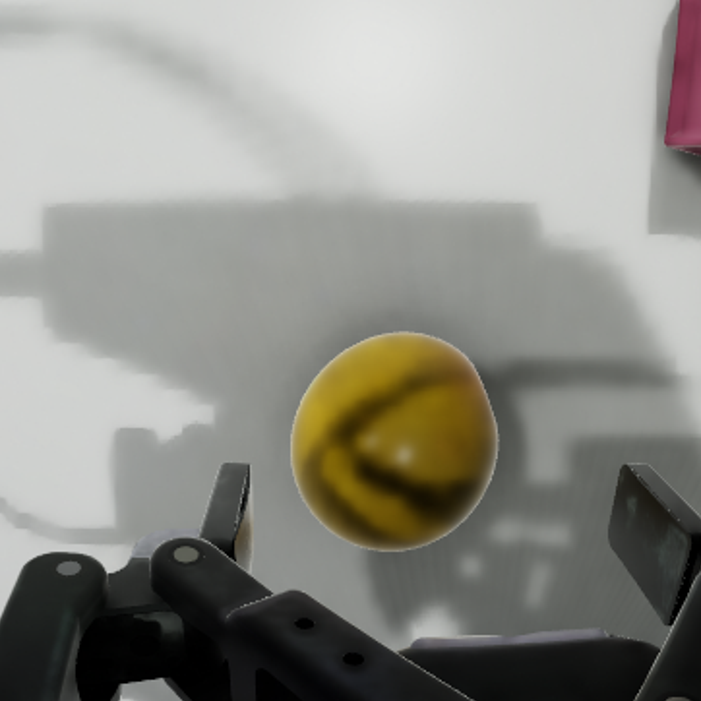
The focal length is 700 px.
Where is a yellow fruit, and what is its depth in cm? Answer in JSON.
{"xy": [407, 456], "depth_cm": 16.9}
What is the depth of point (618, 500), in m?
0.15
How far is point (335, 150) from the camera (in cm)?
20.0
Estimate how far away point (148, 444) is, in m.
0.23
